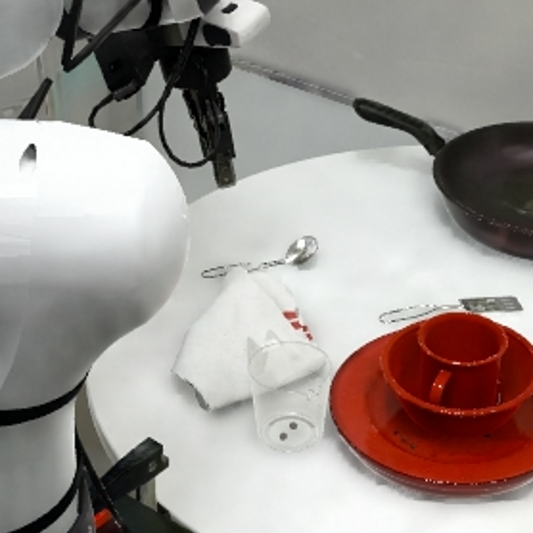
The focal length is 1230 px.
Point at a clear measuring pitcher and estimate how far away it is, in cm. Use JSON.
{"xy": [292, 367], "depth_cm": 126.6}
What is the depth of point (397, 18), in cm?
214.3
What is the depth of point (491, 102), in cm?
211.4
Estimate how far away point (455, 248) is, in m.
1.576
